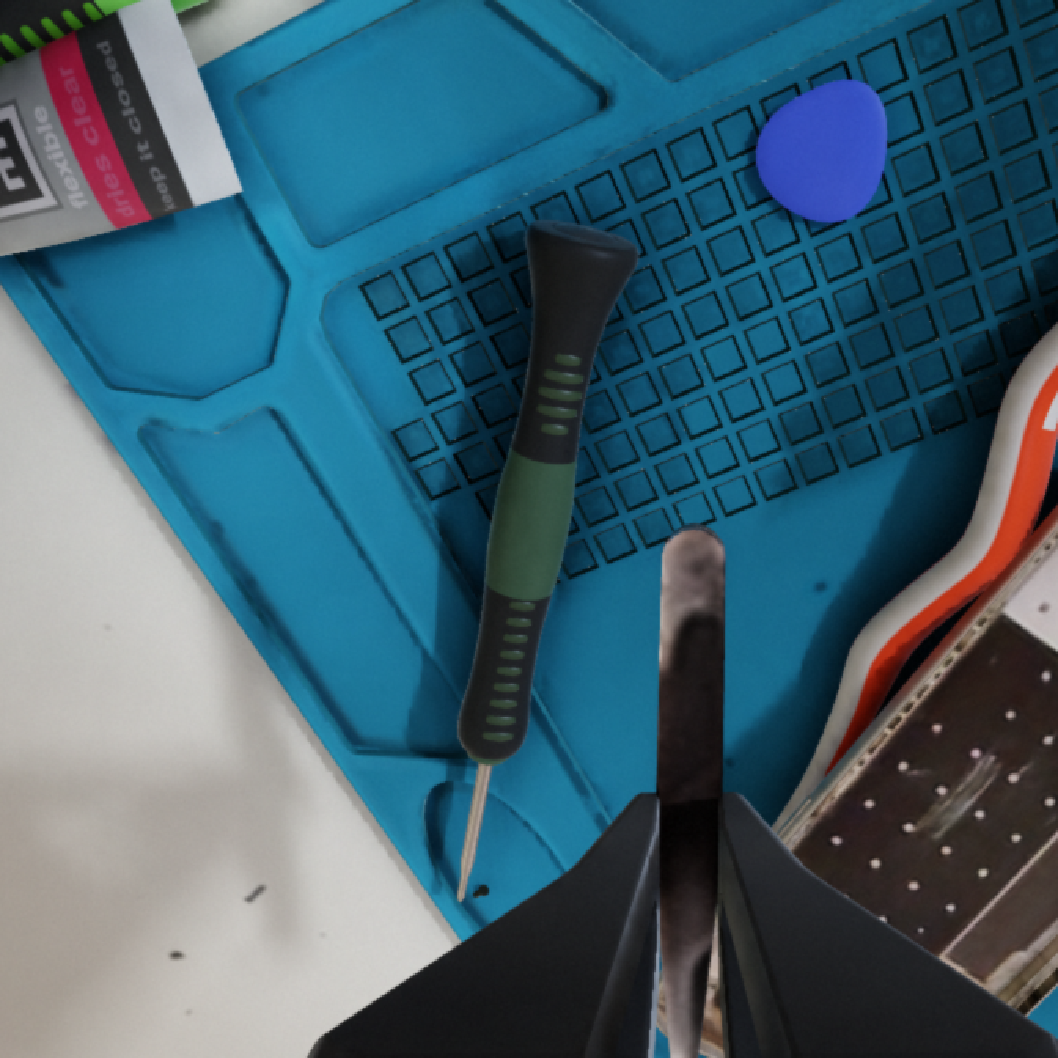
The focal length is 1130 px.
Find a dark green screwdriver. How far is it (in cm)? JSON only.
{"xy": [588, 263], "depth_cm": 17.1}
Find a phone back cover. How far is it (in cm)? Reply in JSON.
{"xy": [1046, 785], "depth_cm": 22.1}
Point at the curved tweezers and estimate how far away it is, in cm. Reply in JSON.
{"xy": [694, 750], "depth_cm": 14.3}
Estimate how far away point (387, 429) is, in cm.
20.1
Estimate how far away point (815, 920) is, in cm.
10.2
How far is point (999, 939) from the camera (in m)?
0.236
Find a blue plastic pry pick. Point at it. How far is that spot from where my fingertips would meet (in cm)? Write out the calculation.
Where the fingertips would meet: pixel (688, 834), depth: about 15.3 cm
Blue plastic pry pick: pixel (824, 150), depth: about 17.8 cm
Ahead = object depth - fingertip depth = 17.8 - 15.3 = 2.5 cm
Right of the fingertips: about 2.1 cm
Down from the fingertips: about -10.3 cm
Distance = sqrt(ahead^2 + right^2 + down^2) = sqrt(2.5^2 + 2.1^2 + (-10.3)^2) = 10.8 cm
